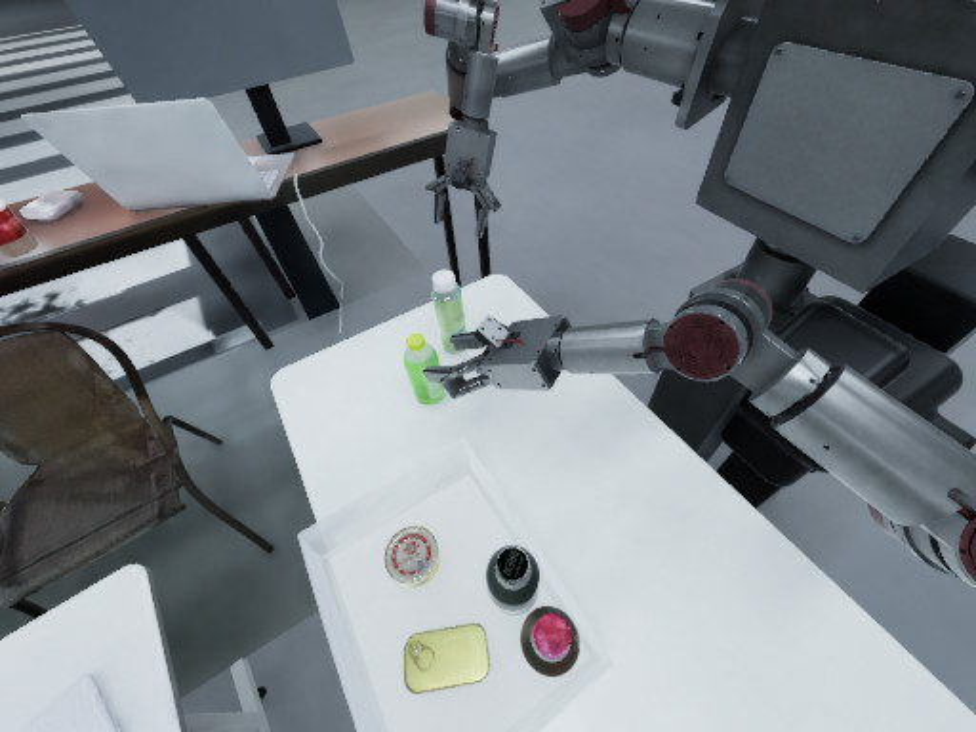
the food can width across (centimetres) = 7.8
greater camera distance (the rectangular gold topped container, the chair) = chair
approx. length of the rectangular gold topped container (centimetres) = 9.8
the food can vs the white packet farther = white packet
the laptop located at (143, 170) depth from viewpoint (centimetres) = 90.1
